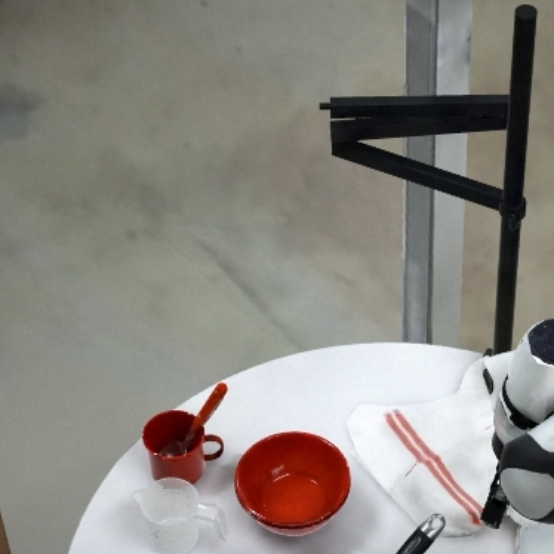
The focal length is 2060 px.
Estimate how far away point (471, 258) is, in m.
4.236
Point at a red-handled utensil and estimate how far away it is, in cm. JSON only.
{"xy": [209, 406], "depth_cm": 289.9}
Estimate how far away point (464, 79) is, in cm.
312.4
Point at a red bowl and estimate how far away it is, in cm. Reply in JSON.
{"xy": [277, 468], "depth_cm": 295.8}
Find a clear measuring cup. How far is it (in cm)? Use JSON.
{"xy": [166, 517], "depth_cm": 292.9}
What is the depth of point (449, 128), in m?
2.862
